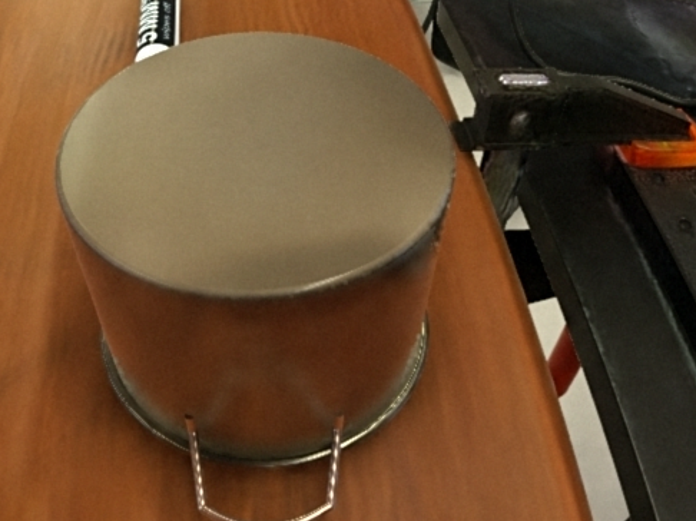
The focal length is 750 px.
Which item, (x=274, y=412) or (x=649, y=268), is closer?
(x=274, y=412)

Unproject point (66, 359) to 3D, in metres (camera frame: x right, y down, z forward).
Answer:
(-0.080, 0.028, 0.201)

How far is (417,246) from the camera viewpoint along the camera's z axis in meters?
0.15

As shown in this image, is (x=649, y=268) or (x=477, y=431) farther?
(x=649, y=268)

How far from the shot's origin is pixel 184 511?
17.4cm

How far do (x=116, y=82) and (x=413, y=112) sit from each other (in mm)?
73

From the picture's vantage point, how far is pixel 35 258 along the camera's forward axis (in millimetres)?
226

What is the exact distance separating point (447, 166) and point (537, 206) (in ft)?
0.45

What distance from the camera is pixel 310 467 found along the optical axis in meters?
0.18

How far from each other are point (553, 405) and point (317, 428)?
0.07 meters

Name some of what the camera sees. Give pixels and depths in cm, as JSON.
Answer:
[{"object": "silver metal pot", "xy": [258, 248], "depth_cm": 14.2}]

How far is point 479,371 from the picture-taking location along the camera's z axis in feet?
0.68

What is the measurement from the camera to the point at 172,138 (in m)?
0.16

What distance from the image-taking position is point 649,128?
0.928 feet

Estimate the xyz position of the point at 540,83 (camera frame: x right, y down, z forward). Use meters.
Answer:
(0.070, -0.064, 0.259)

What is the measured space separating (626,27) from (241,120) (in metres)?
0.30

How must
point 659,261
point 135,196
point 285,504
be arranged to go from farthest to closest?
point 659,261 > point 285,504 > point 135,196

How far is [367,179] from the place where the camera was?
6.14 inches
